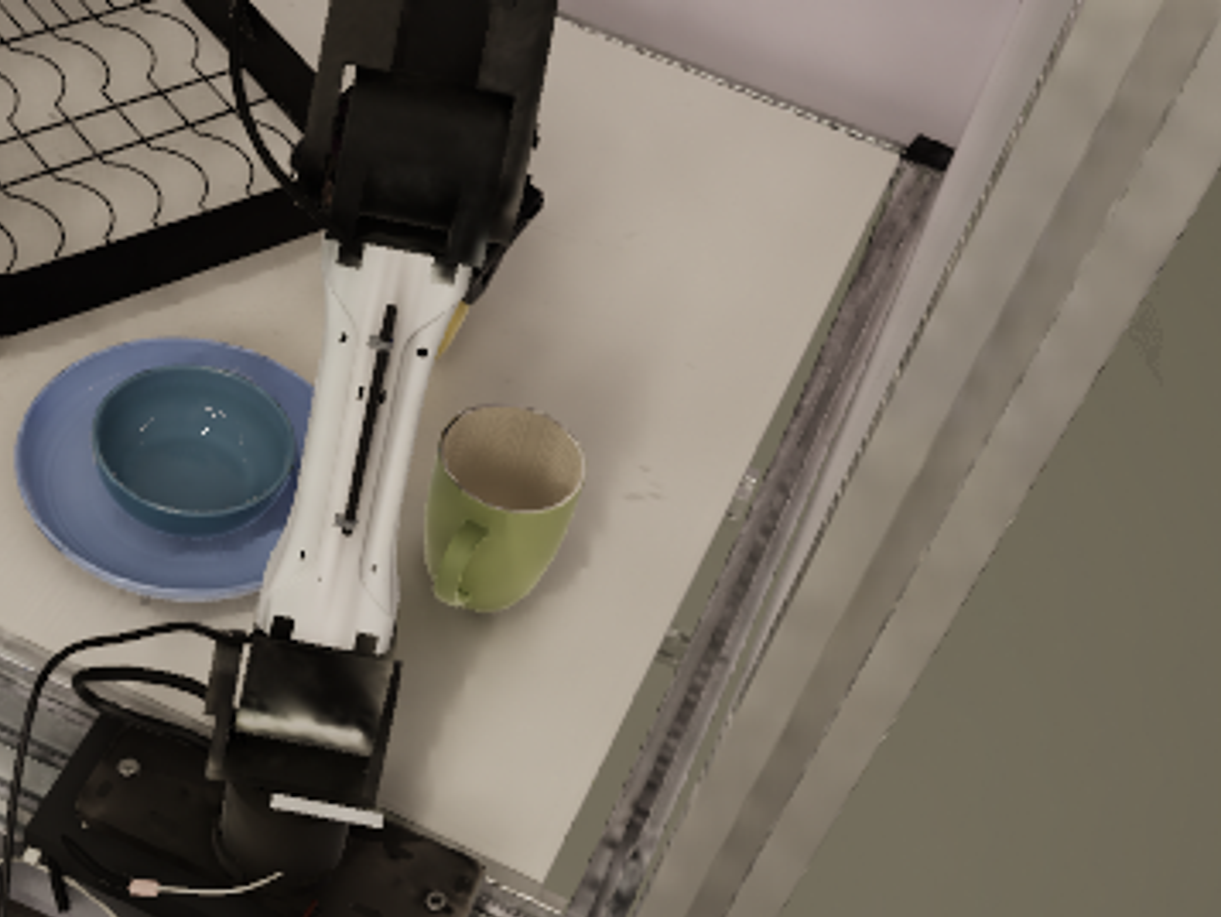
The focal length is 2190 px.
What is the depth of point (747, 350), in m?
1.43
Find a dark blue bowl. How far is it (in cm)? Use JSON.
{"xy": [224, 470], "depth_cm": 128.9}
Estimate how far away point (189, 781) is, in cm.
112.1
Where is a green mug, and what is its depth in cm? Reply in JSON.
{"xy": [524, 504], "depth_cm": 127.2}
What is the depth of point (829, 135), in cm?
158.1
